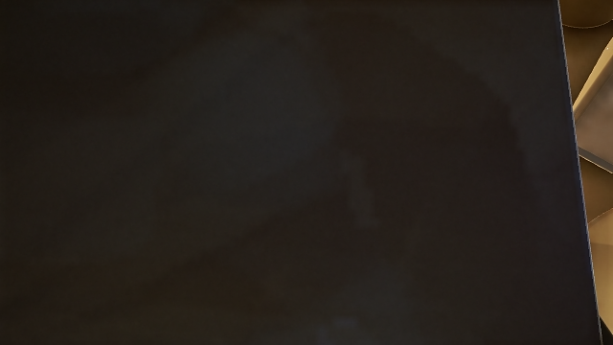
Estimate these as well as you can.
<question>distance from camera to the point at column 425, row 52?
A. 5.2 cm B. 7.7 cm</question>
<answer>B. 7.7 cm</answer>
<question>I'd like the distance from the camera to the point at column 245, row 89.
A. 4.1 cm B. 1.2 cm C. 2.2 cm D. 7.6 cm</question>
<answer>D. 7.6 cm</answer>
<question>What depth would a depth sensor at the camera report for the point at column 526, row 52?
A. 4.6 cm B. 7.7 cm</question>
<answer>B. 7.7 cm</answer>
